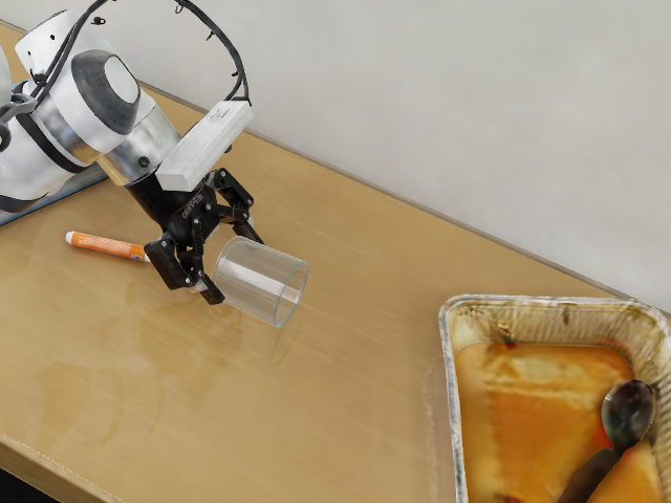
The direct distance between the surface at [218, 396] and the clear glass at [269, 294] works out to 0.124 m.
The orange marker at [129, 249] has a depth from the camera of 1.144 m.
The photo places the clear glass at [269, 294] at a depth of 1.055 m.
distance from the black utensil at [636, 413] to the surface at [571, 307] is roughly 0.136 m
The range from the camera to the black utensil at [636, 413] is 1.055 m.
